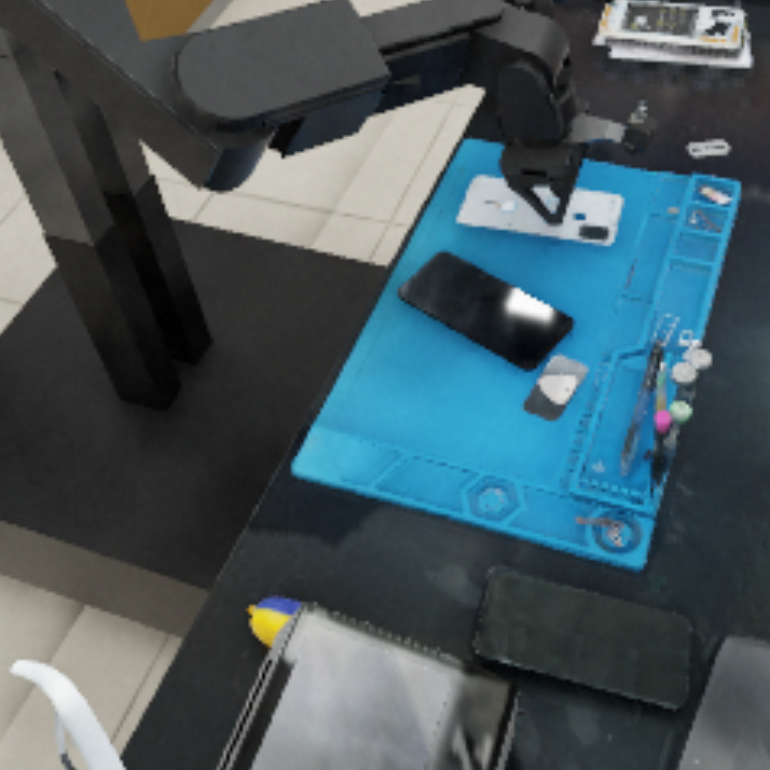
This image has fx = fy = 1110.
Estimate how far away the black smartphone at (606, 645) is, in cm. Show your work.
True size ≈ 15.3 cm
Edges: (482, 615), (688, 666)
Size in the image = √((688 − 482)² + (666 − 615)²) = 212 px
Depth = focal length × true size / size in the image = 1110 × 15.3 / 212 = 80.1 cm
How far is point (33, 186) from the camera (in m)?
1.35
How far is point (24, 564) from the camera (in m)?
1.64
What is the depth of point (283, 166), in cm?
238.6
